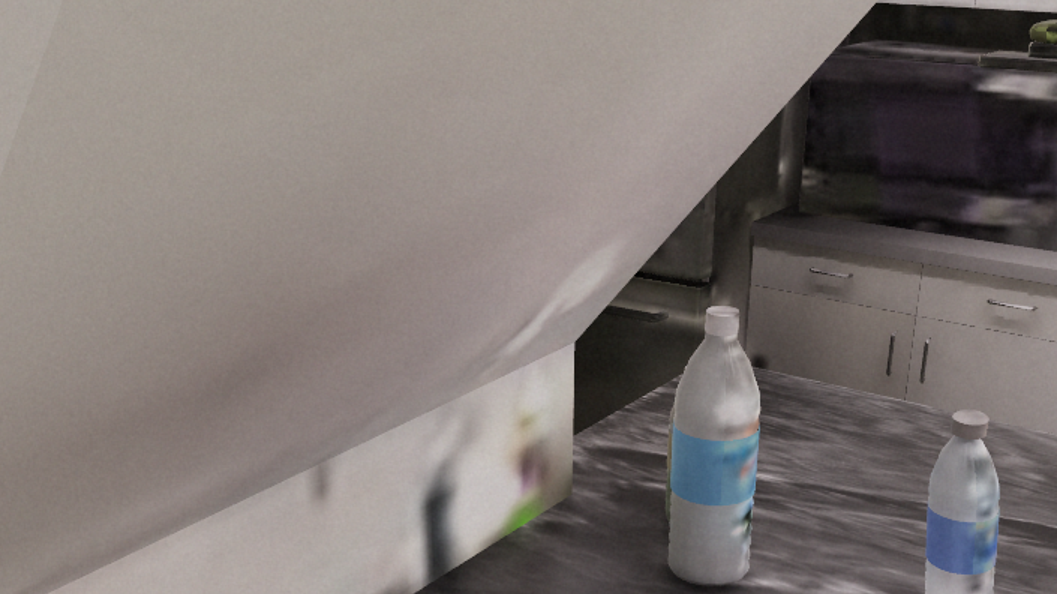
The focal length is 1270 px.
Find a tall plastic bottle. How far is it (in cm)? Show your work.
Position in the image: (697, 437)
Edges: (704, 584), (725, 306)
Size in pixels = √((725 − 704)² + (584 − 306)²) = 279 px
Physical size ≈ 27.1 cm
Distance = focal length × physical size / size in pixels = 1270 × 27.1 / 279 = 123.4 cm
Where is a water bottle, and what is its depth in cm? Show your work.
Position in the image: (955, 473)
Edges: (926, 538), (996, 542)
Size in pixels = √((996 − 926)² + (542 − 538)²) = 70 px
Physical size ≈ 5.8 cm
Distance = focal length × physical size / size in pixels = 1270 × 5.8 / 70 = 105.2 cm
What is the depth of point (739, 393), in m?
1.146
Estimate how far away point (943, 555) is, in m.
1.113
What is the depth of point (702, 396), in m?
1.148
